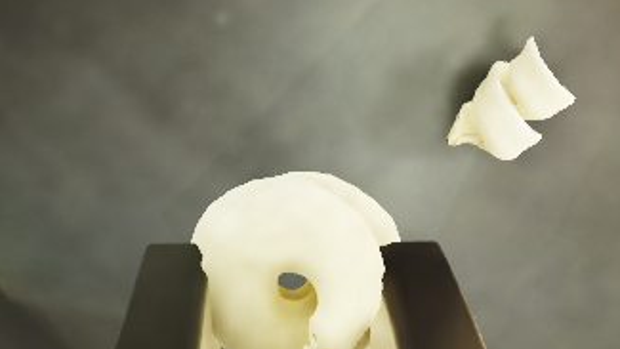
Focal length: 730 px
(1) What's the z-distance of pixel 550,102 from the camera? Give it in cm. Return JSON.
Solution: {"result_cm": 16.8}
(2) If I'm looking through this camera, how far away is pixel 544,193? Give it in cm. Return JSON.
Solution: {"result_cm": 20.0}
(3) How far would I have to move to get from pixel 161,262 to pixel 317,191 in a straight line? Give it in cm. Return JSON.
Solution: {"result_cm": 1.7}
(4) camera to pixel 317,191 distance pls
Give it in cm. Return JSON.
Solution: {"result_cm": 6.4}
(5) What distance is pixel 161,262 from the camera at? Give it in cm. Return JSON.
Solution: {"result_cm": 6.9}
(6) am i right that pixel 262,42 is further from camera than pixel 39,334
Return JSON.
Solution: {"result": false}
